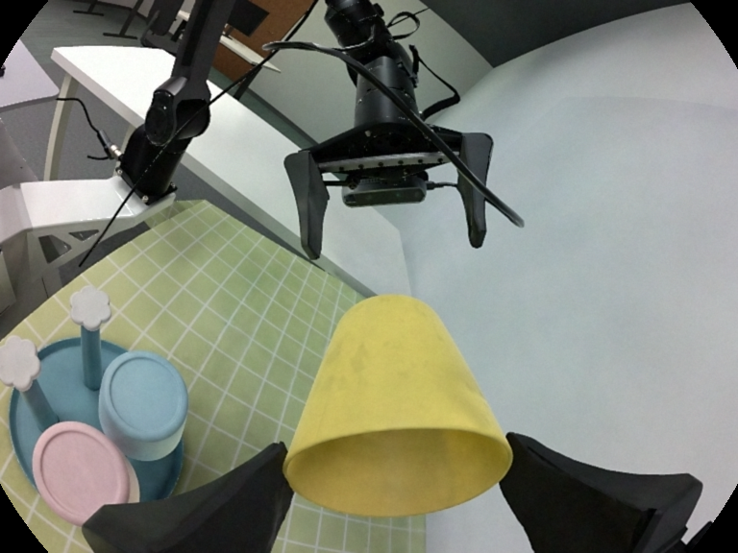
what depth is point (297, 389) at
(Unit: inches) 14.8 inches
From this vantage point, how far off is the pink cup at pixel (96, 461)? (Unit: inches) 3.1 inches
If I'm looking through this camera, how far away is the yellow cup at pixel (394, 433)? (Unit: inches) 5.1 inches
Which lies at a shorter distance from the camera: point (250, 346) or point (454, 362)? point (454, 362)
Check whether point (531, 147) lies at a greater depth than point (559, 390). yes
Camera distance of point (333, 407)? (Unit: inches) 2.9 inches
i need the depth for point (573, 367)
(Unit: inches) 13.6 inches
